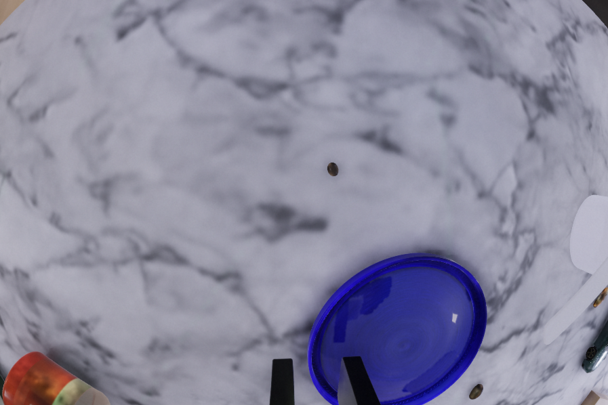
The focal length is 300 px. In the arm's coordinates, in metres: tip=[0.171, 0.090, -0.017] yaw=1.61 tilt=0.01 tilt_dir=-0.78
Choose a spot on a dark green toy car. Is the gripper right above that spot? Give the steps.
Dark green toy car: at (591, 356)
Spot straight below the gripper: (311, 346)
Error right in the picture ≈ 0.225 m
Error up in the picture ≈ -0.052 m
Picture right, in the arm's axes = (cos(yaw), sin(yaw)) = (cos(1.61), sin(1.61)) = (-0.039, 0.999)
Picture up, in the arm's axes = (-sin(yaw), cos(yaw)) = (-0.999, -0.039)
Move = error right × picture right + error up × picture up = 0.225 × (-0.039, 0.999) + (-0.052) × (-0.999, -0.039) = (0.043, 0.227) m
New position = tip + move = (0.171, 0.090) + (0.043, 0.227) = (0.214, 0.317) m
Length of the move = √(0.043² + 0.227²) = 0.231 m
Lined up (within 0.02 m)? 0.231 ≥ 0.02, so no
